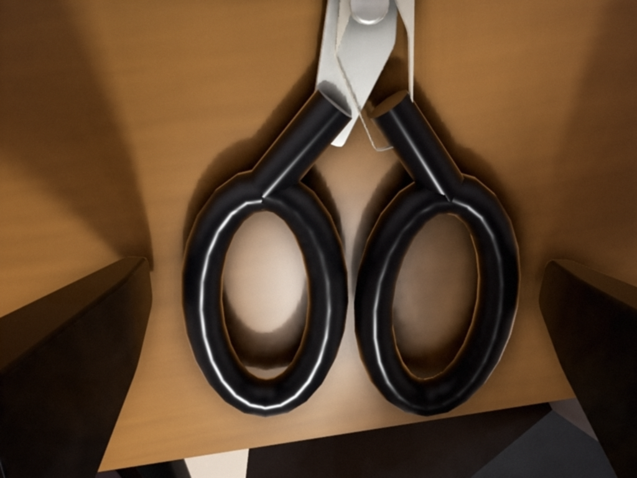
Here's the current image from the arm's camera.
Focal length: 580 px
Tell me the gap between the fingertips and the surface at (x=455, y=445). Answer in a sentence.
Distance from the claw tips to the surface at (x=455, y=445) is estimated at 73 mm.
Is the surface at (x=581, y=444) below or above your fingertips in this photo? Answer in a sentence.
In the photo, the surface at (x=581, y=444) is below the fingertips.
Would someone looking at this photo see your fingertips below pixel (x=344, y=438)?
Nope.
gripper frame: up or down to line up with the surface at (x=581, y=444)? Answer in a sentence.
In gripper coordinates, the vertical direction toward the surface at (x=581, y=444) is down.
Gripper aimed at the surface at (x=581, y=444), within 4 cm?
Nope.
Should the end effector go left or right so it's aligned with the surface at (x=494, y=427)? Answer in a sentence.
Relative to the gripper, the surface at (x=494, y=427) is on the right.
